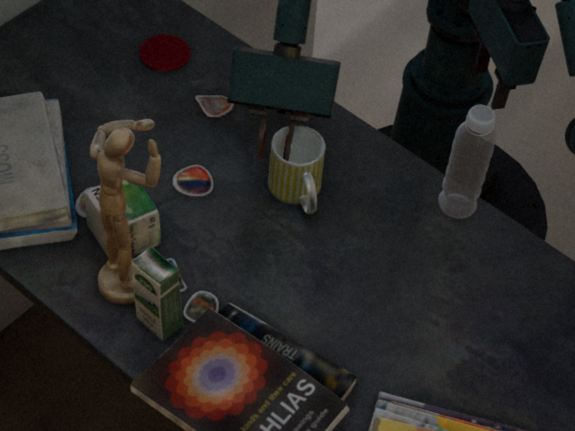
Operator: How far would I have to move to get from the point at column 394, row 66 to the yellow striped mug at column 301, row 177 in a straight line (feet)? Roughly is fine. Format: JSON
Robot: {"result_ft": 5}
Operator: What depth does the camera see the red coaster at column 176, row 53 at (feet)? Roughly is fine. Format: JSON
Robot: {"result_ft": 6}
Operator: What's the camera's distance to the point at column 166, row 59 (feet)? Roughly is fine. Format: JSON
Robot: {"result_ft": 6}
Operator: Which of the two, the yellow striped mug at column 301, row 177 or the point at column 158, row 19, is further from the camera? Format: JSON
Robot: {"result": "point at column 158, row 19"}
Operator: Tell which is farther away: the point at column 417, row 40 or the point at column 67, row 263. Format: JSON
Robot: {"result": "point at column 417, row 40"}
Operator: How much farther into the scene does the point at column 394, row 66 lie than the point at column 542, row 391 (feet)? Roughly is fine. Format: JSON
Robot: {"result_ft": 5}
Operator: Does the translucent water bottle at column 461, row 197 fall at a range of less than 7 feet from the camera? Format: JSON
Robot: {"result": true}
